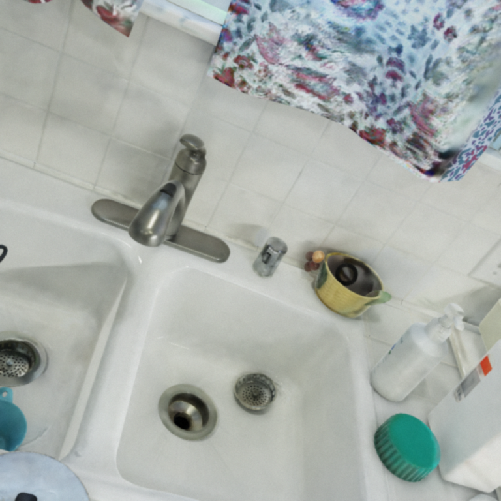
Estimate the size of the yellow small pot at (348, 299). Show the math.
Real span: about 11.9 cm
Edges: (323, 261), (369, 307)
Span in pixels = sqrt((369 - 323)^2 + (307 - 261)^2) = 65 px
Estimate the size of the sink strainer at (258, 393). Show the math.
Real span: about 8.5 cm
Edges: (240, 375), (270, 405)
Span in pixels = sqrt((270 - 240)^2 + (405 - 375)^2) = 42 px
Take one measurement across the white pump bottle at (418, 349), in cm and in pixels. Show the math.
Real span: about 7.0 cm
Edges: (403, 334), (435, 366)
Span in pixels = sqrt((435 - 403)^2 + (366 - 334)^2) = 45 px
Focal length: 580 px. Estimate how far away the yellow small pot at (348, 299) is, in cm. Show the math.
Depth = focal length * real span / span in pixels = 580 * 11.9 / 65 = 106.2 cm
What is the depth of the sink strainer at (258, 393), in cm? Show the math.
Depth = focal length * real span / span in pixels = 580 * 8.5 / 42 = 117.4 cm
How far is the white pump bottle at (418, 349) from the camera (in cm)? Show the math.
Depth = focal length * real span / span in pixels = 580 * 7.0 / 45 = 90.2 cm
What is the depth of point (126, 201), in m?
1.091
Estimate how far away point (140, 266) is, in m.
1.013
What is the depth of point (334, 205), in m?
1.082
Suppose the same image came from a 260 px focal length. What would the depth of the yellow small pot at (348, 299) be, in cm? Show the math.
Depth = focal length * real span / span in pixels = 260 * 11.9 / 65 = 47.6 cm
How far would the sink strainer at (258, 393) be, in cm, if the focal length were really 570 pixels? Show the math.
Depth = focal length * real span / span in pixels = 570 * 8.5 / 42 = 115.4 cm
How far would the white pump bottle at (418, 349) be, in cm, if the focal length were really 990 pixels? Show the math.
Depth = focal length * real span / span in pixels = 990 * 7.0 / 45 = 154.0 cm
